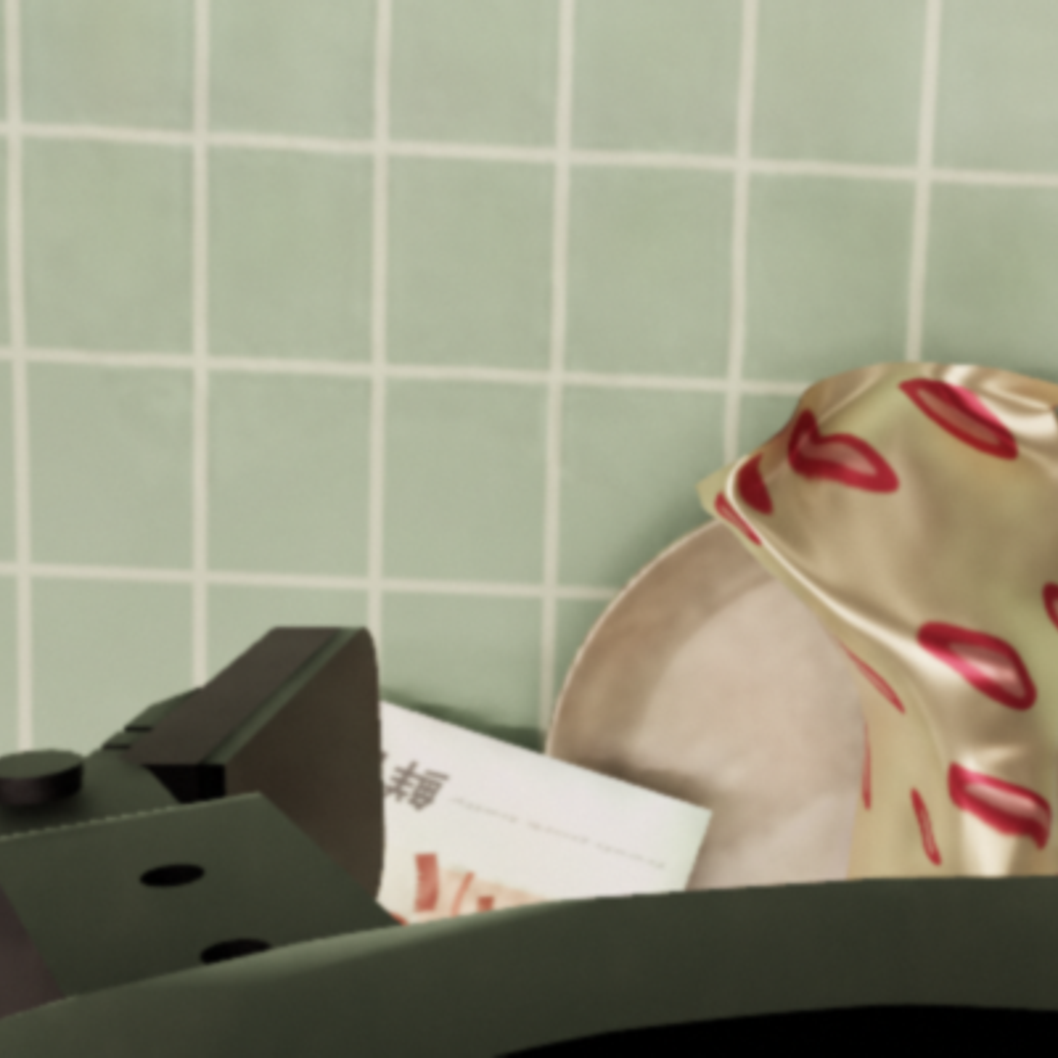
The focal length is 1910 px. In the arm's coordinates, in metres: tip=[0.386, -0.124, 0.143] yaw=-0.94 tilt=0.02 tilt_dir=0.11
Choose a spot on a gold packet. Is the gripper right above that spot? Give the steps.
Gold packet: pixel (977, 482)
Going straight down, the gripper lands at: (810, 420)
Error right in the picture: about 0.033 m
Error up in the picture: about -0.011 m
Picture right, in the arm's axes = (cos(yaw), sin(yaw)) = (cos(-0.94), sin(-0.94)) = (0.590, -0.808)
Picture up, in the arm's axes = (-sin(yaw), cos(yaw)) = (0.808, 0.590)
Move = error right * picture right + error up * picture up = 0.033 * (0.590, -0.808) + (-0.011) * (0.808, 0.590) = (0.011, -0.033) m
Target = tip + move = (0.386, -0.124) + (0.011, -0.033) = (0.397, -0.157) m
Length of the move = sqrt(0.011^2 + (-0.033)^2) = 0.035 m
Lined up (within 0.02 m)? 0.035 >= 0.02, so no
